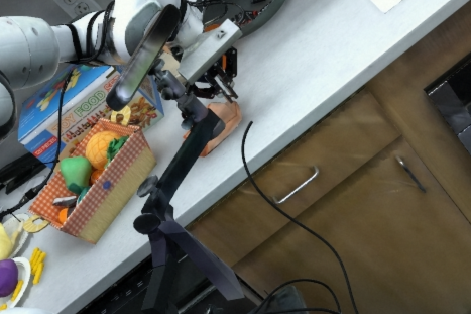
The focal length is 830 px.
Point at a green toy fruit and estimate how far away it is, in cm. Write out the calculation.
Pixel: (77, 170)
Edges: (76, 156), (76, 193)
Size in the image = 193 - 156 = 37 px
Physical size ≈ 8.0 cm
Depth = focal length * physical size / size in the image = 830 * 8.0 / 37 = 179.5 cm
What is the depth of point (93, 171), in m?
1.859
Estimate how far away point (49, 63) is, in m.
1.247
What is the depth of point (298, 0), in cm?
185.0
